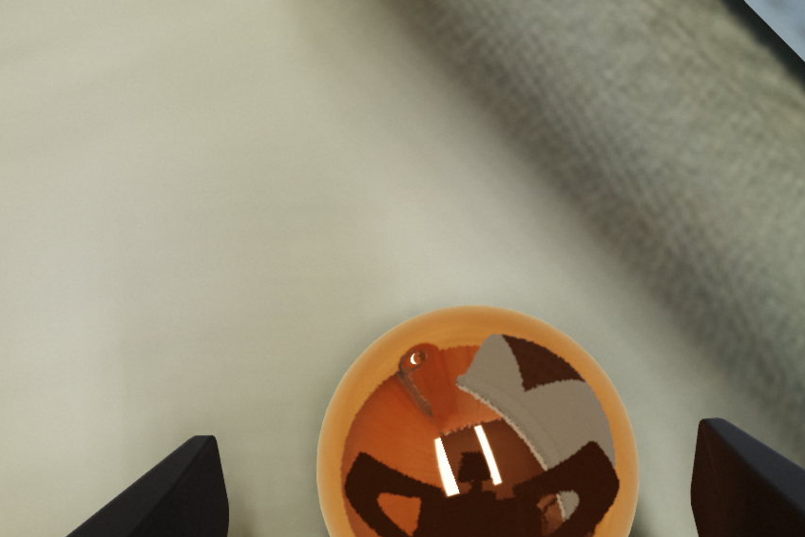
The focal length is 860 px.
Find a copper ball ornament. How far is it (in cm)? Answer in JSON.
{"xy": [454, 493], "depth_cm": 10.4}
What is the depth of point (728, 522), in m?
0.099
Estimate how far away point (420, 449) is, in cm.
10.6
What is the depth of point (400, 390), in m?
0.111
